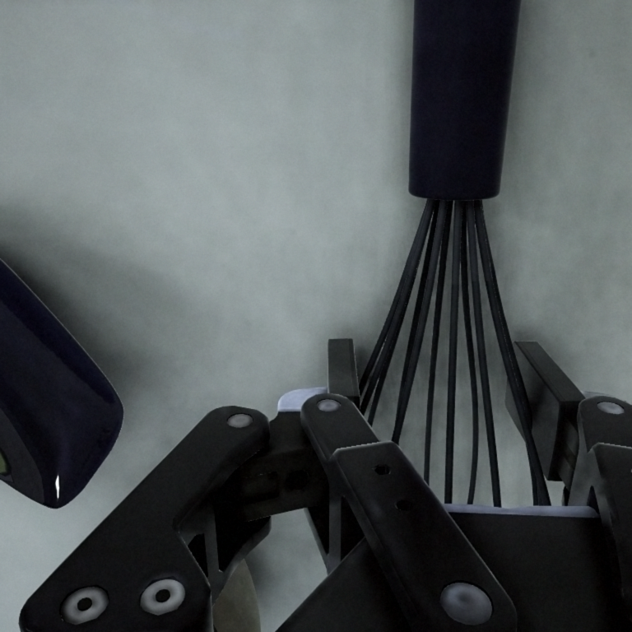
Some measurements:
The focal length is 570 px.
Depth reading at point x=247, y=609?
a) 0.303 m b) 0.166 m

b

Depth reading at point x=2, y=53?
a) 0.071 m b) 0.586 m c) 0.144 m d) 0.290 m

c

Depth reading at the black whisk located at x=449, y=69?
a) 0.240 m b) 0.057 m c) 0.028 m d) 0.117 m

d

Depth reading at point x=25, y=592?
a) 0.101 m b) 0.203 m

b

